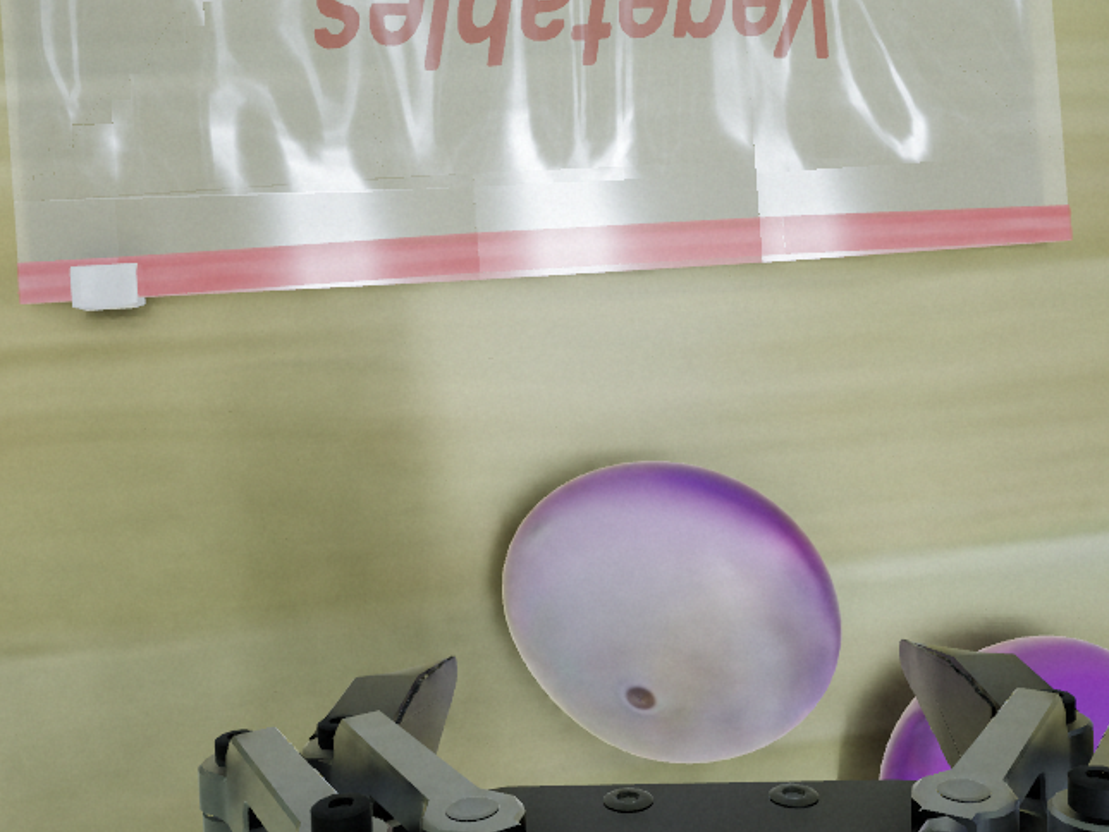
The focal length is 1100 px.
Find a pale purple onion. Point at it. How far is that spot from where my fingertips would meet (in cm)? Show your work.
Where the fingertips would meet: pixel (678, 652), depth ≈ 22.7 cm
Pale purple onion: pixel (594, 597), depth ≈ 24.3 cm
Ahead = object depth - fingertip depth = 24.3 - 22.7 = 1.6 cm
Right of the fingertips ≈ -1.8 cm
Down from the fingertips ≈ -0.8 cm
Straight-line distance = √(ahead² + right² + down²) = √(1.6² + (-1.8)² + (-0.8)²) = 2.5 cm
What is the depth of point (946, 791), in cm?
11.6
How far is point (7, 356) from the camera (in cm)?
27.6
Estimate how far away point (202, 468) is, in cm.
28.3
